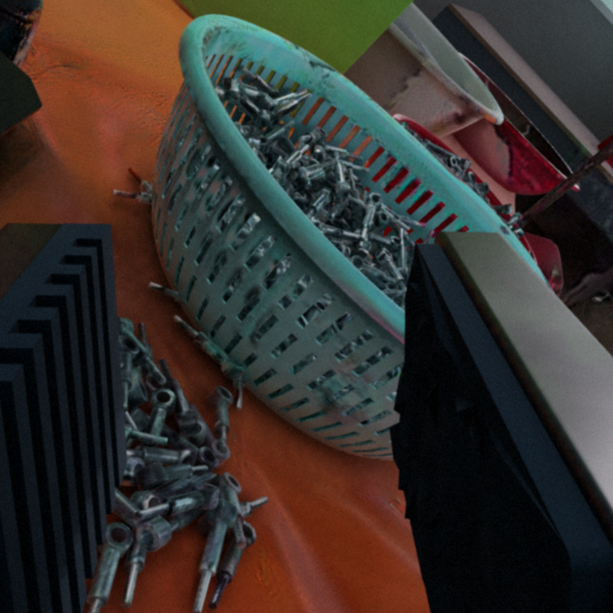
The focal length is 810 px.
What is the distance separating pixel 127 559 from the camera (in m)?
0.270

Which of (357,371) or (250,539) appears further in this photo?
(357,371)

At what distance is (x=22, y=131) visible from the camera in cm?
40.7

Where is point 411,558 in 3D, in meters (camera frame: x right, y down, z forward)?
(0.052, 0.124, 0.399)

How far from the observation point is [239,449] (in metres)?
0.360

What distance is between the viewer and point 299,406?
1.250 feet

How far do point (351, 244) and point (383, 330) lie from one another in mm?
219

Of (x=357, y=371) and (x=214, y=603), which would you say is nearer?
(x=214, y=603)

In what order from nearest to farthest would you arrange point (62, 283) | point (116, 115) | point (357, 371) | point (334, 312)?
point (62, 283) < point (334, 312) < point (357, 371) < point (116, 115)

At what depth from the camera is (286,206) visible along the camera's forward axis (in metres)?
0.321

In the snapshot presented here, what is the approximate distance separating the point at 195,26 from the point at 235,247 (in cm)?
11.4

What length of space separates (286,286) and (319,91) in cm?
24.8

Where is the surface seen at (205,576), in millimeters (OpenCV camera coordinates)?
(-35, 95, 285)

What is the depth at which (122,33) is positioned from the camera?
59.1 centimetres

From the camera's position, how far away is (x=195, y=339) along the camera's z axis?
1.257 ft

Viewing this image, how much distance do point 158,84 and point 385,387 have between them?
32.5 cm

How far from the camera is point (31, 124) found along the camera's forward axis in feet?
1.369

